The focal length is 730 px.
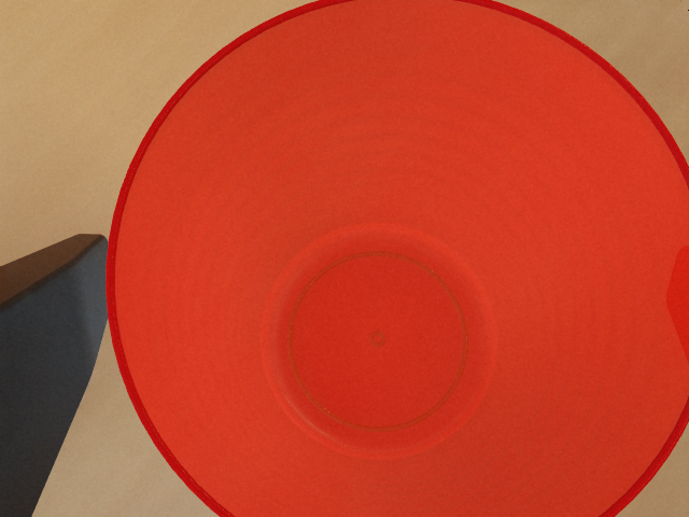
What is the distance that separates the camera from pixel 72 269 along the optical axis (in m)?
0.095

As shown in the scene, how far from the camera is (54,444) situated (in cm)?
9.4

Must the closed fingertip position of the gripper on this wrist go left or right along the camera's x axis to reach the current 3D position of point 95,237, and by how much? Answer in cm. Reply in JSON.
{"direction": "left", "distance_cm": 4.4}

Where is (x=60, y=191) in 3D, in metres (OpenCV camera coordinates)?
(-0.070, -0.017, 0.180)

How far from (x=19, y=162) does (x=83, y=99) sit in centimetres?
2.2

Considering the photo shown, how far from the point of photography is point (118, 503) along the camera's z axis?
6.45 inches

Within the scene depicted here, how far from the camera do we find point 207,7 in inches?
7.56

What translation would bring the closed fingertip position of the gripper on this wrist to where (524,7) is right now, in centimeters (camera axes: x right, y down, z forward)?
(4.0, -6.8, 7.9)

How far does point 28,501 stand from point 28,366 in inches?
0.67

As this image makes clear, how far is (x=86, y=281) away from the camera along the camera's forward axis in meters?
0.101

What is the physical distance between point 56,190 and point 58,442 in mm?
100

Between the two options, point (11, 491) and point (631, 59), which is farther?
point (631, 59)

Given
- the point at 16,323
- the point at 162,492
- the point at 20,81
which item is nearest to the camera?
the point at 16,323

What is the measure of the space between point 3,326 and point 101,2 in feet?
0.449

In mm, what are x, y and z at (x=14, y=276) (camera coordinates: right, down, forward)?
(-40, 2, 89)

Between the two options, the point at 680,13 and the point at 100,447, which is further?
the point at 680,13

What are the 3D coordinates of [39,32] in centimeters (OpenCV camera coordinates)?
(-7.9, -5.8, 19.0)

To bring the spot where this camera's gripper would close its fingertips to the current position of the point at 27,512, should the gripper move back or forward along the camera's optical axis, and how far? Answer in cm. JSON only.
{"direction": "back", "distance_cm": 2.5}

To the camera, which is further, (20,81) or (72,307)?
(20,81)

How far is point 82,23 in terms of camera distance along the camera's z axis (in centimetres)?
19.1

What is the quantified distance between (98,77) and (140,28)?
1.7 centimetres

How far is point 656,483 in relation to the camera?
16.6cm

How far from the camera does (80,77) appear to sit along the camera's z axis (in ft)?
0.615

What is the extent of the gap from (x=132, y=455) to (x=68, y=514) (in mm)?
19

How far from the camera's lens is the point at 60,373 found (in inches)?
3.72

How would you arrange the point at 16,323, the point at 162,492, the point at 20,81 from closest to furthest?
the point at 16,323 < the point at 162,492 < the point at 20,81

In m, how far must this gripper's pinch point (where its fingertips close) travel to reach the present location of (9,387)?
0.056
